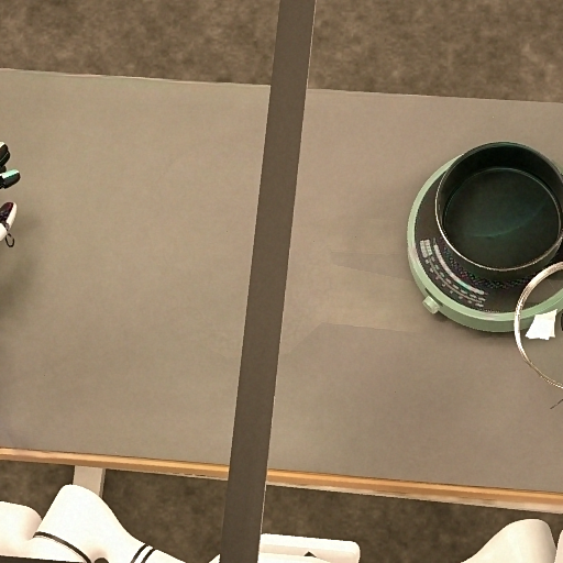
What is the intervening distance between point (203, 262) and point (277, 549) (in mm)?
813

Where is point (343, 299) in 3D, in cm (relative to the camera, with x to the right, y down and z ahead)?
(9.2, 2.7, 338.1)

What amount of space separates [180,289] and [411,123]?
43.2cm

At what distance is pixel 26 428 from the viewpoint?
3.367 metres

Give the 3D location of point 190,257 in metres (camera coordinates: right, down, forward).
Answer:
(-0.136, -0.036, 3.423)

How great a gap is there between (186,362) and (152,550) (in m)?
0.569

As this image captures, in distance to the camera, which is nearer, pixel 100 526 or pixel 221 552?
pixel 221 552

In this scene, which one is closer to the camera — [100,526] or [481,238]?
[100,526]

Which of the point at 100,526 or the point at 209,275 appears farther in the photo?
the point at 209,275

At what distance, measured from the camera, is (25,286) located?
3434mm

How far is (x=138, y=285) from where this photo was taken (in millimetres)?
3417

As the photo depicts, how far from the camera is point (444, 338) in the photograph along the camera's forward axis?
10.985ft

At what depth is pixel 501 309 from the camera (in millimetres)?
3280

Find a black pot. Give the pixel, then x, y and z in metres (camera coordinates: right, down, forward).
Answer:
(485, 219), at (0.298, -0.091, 3.319)

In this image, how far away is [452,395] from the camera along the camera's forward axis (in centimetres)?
332.1

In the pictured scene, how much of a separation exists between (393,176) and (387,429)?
392 millimetres

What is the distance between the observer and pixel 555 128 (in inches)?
135.04

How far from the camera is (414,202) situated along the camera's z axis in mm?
3347
